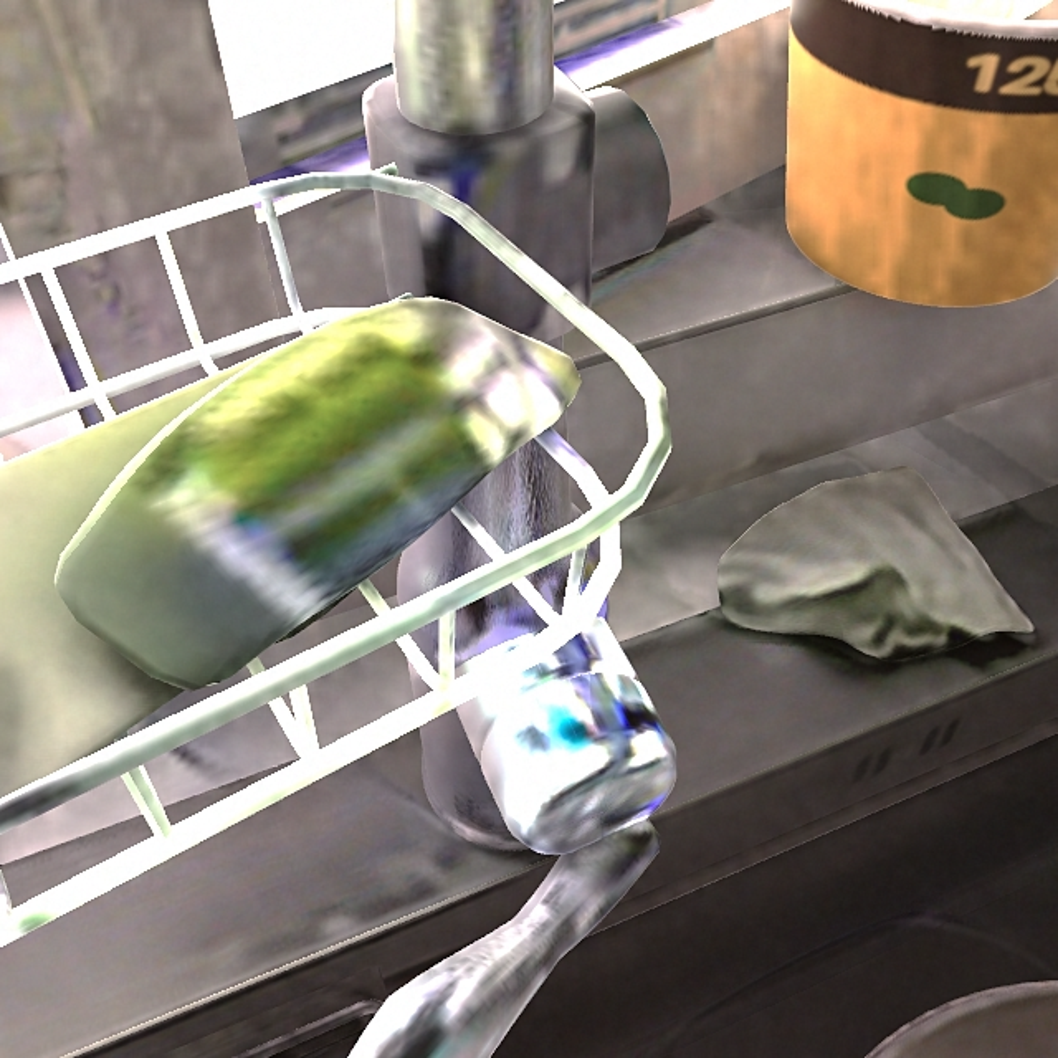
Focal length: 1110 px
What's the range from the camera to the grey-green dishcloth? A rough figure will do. ~39 centimeters
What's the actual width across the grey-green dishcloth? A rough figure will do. ~10 centimeters
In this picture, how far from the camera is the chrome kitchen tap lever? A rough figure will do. ~23 centimeters
